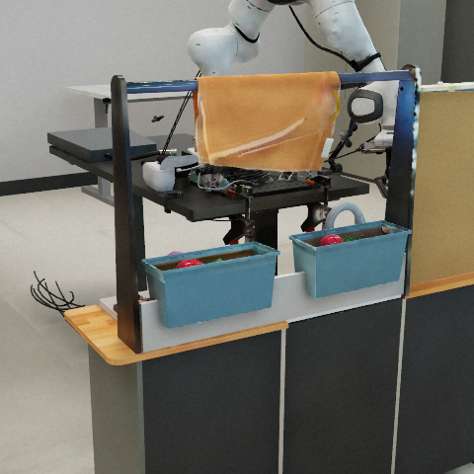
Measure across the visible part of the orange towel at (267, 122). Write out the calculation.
Real size ≈ 18.9 cm
Edges: (265, 74), (269, 170)
Size in pixels = √((269 - 265)² + (170 - 74)²) = 96 px
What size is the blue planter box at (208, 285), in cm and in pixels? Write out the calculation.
Real size ≈ 25.4 cm
Edges: (149, 295), (274, 274)
Size in pixels = √((274 - 149)² + (295 - 274)²) = 127 px
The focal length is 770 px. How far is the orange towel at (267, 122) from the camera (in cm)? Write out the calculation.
Depth = focal length · real size / size in pixels = 770 · 18.9 / 96 = 151.6 cm
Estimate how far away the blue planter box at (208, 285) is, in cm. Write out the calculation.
Depth = focal length · real size / size in pixels = 770 · 25.4 / 127 = 154.0 cm
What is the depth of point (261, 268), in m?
1.53
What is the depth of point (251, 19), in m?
2.18
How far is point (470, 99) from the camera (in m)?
1.79
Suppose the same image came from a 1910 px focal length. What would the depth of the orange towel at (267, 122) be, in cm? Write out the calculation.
Depth = focal length · real size / size in pixels = 1910 · 18.9 / 96 = 376.0 cm
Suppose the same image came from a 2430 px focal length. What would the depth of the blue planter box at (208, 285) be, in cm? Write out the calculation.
Depth = focal length · real size / size in pixels = 2430 · 25.4 / 127 = 486.0 cm
